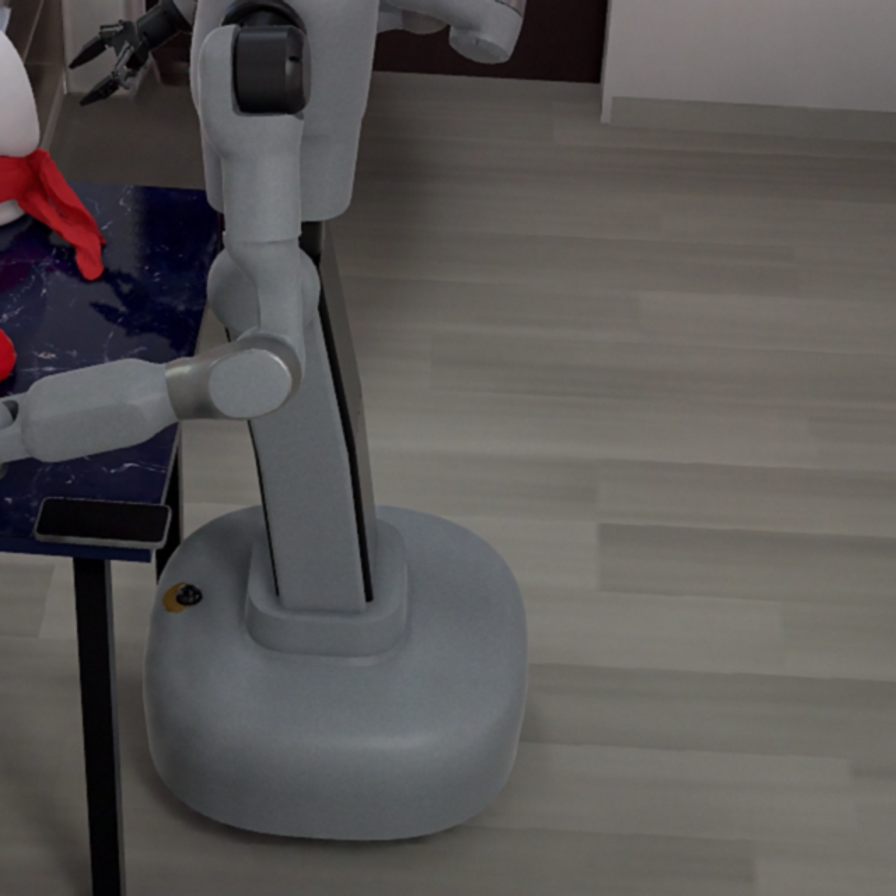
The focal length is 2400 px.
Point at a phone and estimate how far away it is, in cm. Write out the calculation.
Location: (87, 517)
Endpoints: (37, 518), (168, 527)
Span in the image = sqrt((168 - 37)**2 + (527 - 518)**2) = 131 px
Actual span ~ 15.8 cm
Depth = focal length * actual span / span in the image = 2400 * 15.8 / 131 = 289.5 cm
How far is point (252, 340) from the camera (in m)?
2.787
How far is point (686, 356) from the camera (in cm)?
451.5
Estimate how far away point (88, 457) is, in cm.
300.5
